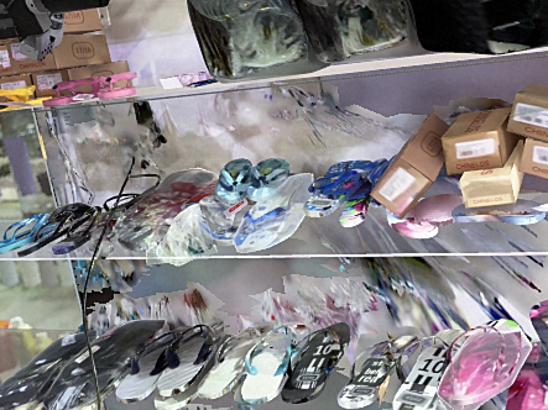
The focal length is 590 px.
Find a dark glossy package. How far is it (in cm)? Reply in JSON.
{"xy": [266, 25], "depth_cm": 96.3}
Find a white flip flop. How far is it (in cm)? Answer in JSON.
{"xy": [267, 387], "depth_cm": 111.4}
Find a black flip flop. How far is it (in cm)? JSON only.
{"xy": [297, 389], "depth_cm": 110.0}
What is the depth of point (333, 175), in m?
1.151
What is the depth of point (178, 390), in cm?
113.5
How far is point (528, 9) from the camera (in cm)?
80.7
